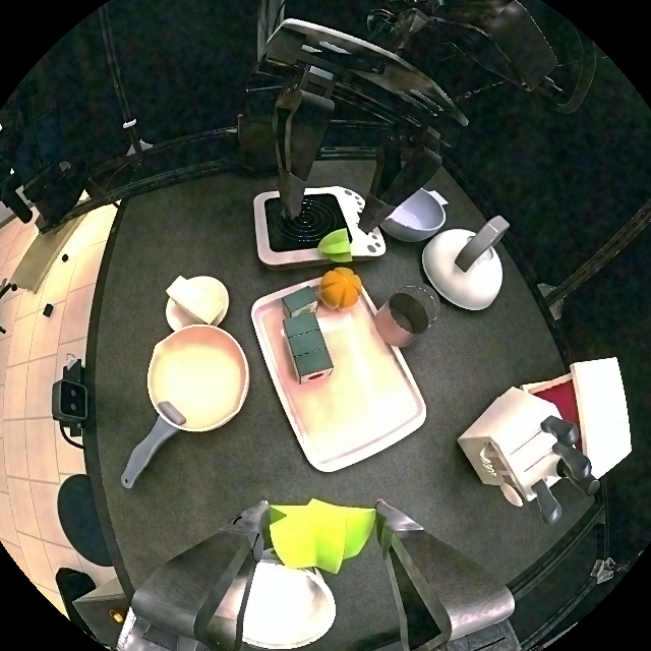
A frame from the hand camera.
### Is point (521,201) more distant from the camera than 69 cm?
no

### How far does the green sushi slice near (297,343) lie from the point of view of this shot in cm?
27.5 cm

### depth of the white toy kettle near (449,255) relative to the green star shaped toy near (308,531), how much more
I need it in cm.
25.0 cm

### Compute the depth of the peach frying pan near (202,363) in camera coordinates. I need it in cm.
29.1 cm

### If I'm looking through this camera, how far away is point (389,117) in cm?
15.3 cm

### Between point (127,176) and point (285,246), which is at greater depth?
point (127,176)

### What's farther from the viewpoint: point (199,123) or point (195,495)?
point (199,123)

